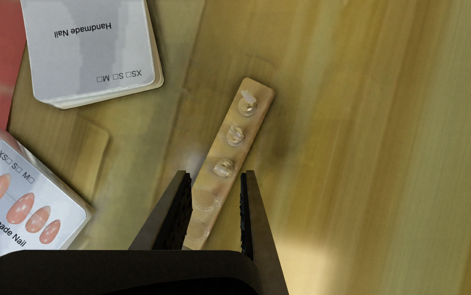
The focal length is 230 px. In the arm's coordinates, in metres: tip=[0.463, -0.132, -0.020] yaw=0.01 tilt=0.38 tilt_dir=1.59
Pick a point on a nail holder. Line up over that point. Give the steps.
Nail holder: pixel (225, 166)
Where the gripper would land: (220, 184)
Offset right in the picture ≈ 0.003 m
Offset up in the picture ≈ 0.012 m
Picture right, in the arm's axes = (cos(yaw), sin(yaw)) = (cos(0.01), sin(0.01)) = (1.000, 0.010)
Picture up, in the arm's axes = (-sin(yaw), cos(yaw)) = (-0.010, 1.000)
Move = offset right × picture right + offset up × picture up = 0.003 × (1.000, 0.010) + 0.012 × (-0.010, 1.000) = (0.003, 0.012) m
Goal = tip + move = (0.463, -0.132) + (0.003, 0.012) = (0.466, -0.120) m
Distance to move = √(0.003² + 0.012²) = 0.012 m
Lined up before the move (within 0.02 m)? 0.012 < 0.02, so yes
